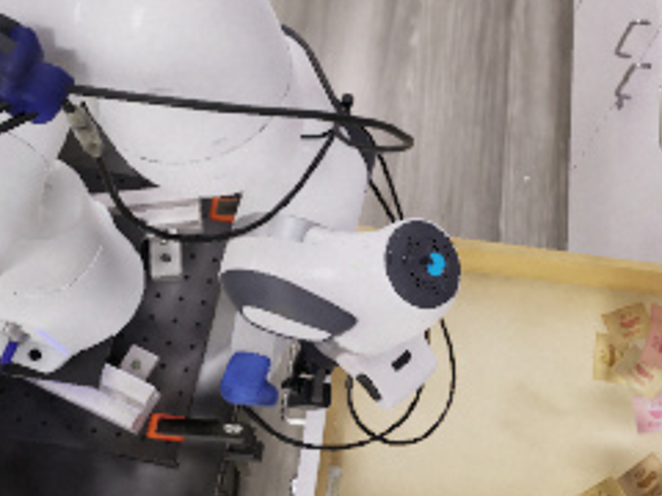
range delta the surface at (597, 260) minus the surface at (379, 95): -96.9 cm
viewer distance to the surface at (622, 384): 111.8 cm
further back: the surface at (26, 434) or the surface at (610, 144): the surface at (610, 144)
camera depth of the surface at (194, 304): 109.4 cm
